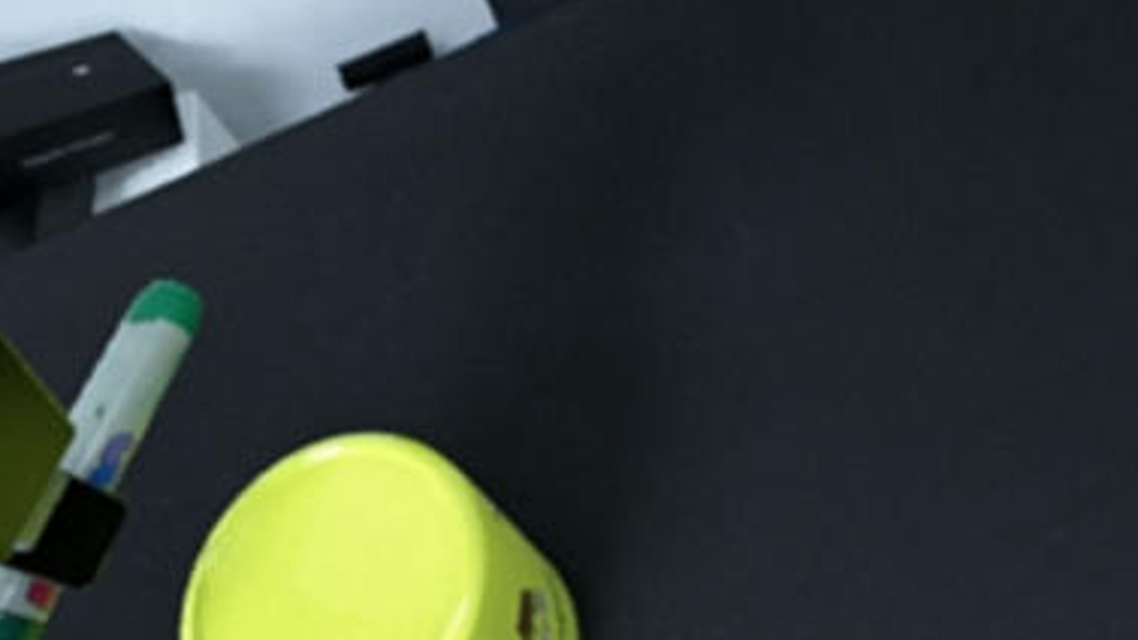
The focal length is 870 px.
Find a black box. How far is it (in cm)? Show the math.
Position in the image: (83, 83)
Endpoints: (10, 57), (59, 190)
Size in pixels = sqrt((59 - 10)**2 + (190 - 57)**2) = 142 px
Real size ~ 11.9 cm
Distance from the camera = focal length * real size / size in pixels = 870 * 11.9 / 142 = 72.9 cm
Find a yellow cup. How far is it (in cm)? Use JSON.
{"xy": [321, 590], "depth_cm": 22.4}
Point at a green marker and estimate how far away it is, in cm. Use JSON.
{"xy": [149, 336], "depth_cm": 21.8}
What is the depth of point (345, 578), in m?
0.23
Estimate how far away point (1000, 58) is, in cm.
38.6
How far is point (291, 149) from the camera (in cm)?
46.7
